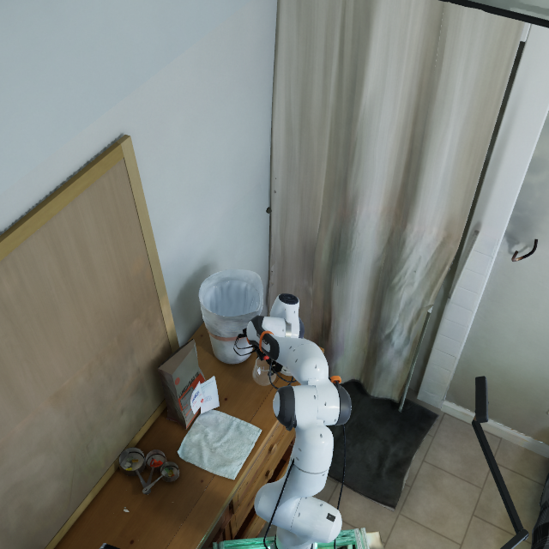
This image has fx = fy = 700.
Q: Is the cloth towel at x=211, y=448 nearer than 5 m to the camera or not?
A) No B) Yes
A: B
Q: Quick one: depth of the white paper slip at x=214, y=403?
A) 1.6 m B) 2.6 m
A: B
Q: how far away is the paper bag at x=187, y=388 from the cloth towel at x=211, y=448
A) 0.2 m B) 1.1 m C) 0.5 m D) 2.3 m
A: A
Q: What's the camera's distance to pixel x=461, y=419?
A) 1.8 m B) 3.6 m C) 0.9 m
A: B
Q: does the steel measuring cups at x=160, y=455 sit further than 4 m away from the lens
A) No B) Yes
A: A
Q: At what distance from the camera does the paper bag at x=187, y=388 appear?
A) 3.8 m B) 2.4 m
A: B
